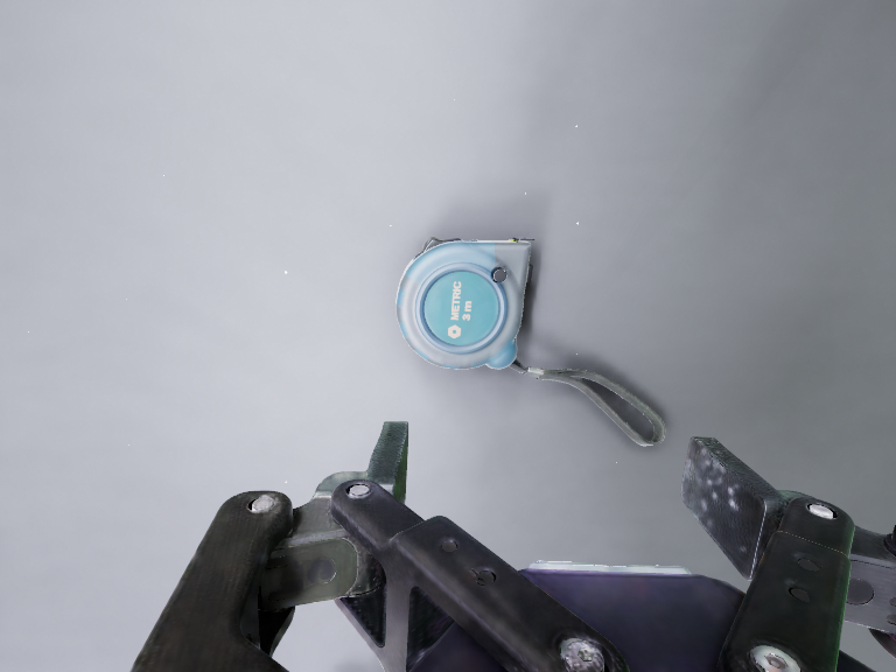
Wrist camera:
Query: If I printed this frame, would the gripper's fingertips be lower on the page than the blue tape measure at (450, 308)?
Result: Yes.
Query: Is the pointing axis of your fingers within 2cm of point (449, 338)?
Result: no
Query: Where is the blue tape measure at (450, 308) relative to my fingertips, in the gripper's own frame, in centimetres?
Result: Go 2.9cm left, 3.1cm up and 7.0cm forward.
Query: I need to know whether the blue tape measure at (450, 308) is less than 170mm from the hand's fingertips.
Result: yes
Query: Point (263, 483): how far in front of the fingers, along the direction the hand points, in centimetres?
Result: Close to 10.3cm.
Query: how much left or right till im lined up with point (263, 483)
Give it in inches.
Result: Roughly 5.4in left for point (263, 483).
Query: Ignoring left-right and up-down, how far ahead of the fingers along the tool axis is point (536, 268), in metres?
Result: Approx. 0.103m.
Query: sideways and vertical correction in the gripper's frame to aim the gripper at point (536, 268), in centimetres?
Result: Shift 1.5cm right and 4.5cm up.
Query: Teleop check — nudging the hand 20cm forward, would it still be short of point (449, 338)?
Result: no
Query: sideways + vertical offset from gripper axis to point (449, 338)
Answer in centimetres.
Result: Shift 2.9cm left and 1.6cm up.
